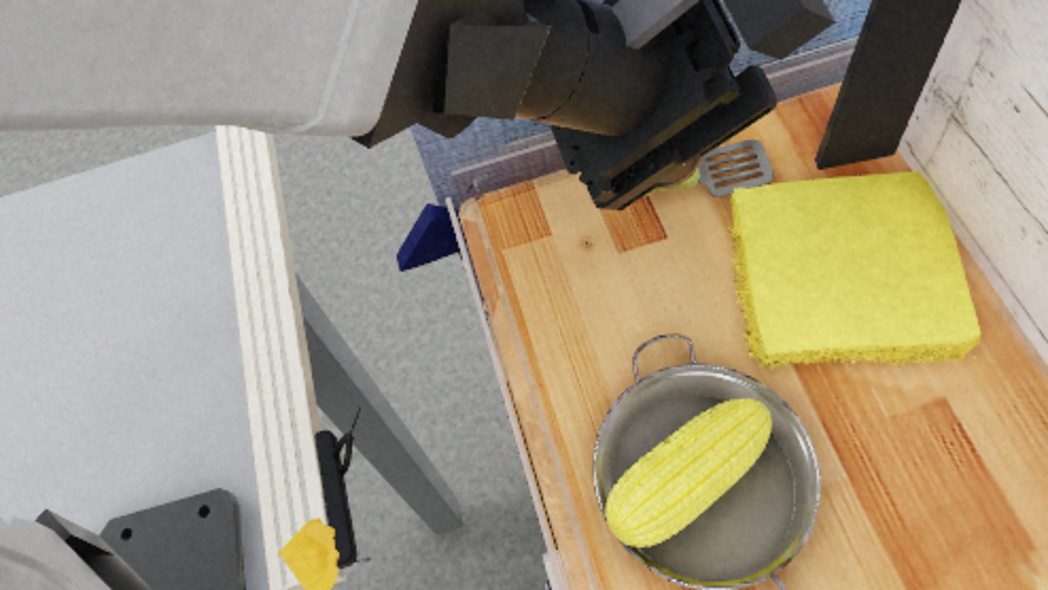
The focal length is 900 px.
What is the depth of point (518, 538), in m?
1.29
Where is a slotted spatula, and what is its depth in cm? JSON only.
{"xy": [762, 158], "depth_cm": 51.9}
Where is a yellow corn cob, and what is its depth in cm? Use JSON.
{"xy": [648, 495], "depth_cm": 38.9}
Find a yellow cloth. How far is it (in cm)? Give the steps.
Location: (909, 274)
Opposite edges: (736, 282), (960, 264)
Apparent size = sqrt((960 - 736)**2 + (282 - 264)**2) = 225 px
Physical size ~ 11.4 cm
Depth = focal length * physical size / apparent size = 900 * 11.4 / 225 = 45.6 cm
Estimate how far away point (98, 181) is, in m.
0.60
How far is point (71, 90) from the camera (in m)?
0.18
